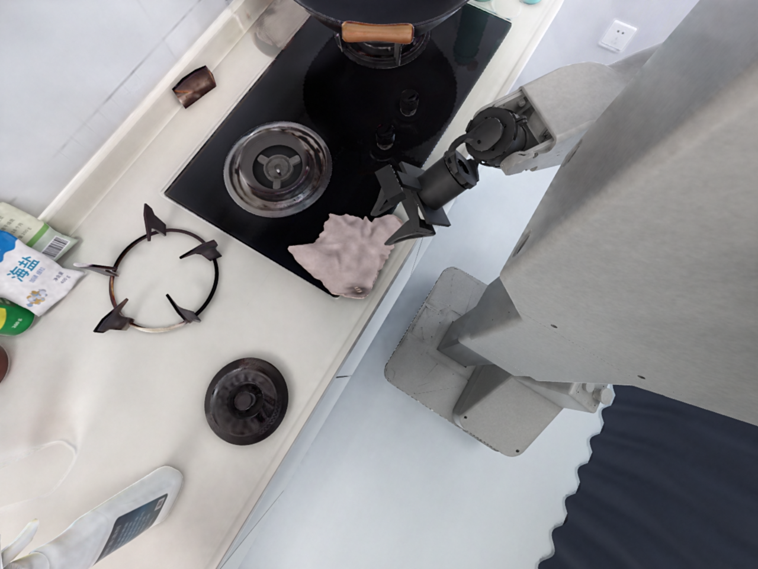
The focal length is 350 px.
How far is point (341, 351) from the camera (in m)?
0.61
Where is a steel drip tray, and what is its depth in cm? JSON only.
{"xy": [259, 140], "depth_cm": 71.6}
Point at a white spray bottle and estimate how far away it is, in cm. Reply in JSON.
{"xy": [80, 550], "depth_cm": 38.8}
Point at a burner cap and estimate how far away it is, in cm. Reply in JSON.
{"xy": [233, 405], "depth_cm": 59.1}
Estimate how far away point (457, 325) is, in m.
1.10
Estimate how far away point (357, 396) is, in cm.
145.5
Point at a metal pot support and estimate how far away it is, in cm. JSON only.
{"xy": [115, 322], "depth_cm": 59.1}
